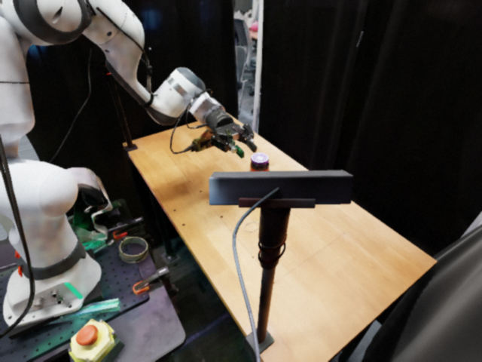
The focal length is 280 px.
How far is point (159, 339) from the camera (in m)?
0.69
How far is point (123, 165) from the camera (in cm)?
145.9
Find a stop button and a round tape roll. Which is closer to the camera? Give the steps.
Stop button: pixel (92, 347), depth ≈ 61.5 cm
Round tape roll: pixel (139, 258), depth ≈ 84.3 cm
Compare the depths: 61.5 < 84.3
Closer to the camera: stop button
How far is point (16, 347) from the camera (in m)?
0.66
